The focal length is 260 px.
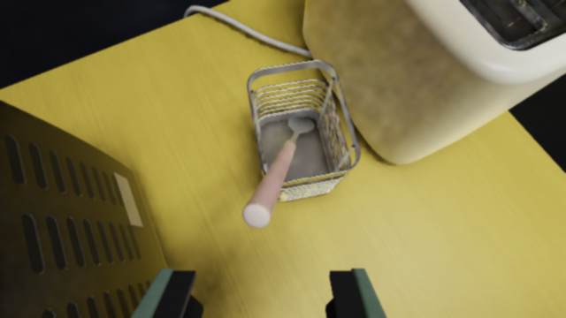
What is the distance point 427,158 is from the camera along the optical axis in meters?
0.30

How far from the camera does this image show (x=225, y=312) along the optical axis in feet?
0.82

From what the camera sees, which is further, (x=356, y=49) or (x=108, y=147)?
(x=108, y=147)

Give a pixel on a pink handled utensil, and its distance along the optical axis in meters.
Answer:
(255, 217), 0.132 meters

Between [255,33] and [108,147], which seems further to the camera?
[255,33]

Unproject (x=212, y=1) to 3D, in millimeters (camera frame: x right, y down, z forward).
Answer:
(-152, -342, 569)

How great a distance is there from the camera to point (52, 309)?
11.0 centimetres

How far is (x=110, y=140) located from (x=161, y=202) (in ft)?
0.33

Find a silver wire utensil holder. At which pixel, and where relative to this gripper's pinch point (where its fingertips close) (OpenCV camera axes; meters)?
(308, 171), offset (0.034, -0.033, 0.189)

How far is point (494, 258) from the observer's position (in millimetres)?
268

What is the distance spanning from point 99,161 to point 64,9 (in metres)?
0.39

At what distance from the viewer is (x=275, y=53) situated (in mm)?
347

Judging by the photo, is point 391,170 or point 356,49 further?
point 391,170

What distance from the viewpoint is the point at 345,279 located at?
0.283 ft

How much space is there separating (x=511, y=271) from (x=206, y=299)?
30.5cm

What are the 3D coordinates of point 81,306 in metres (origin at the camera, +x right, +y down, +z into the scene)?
(-0.095, 0.070, 0.124)

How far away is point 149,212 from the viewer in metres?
0.28

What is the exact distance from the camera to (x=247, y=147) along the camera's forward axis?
30.4cm

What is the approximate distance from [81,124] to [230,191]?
19.8 cm
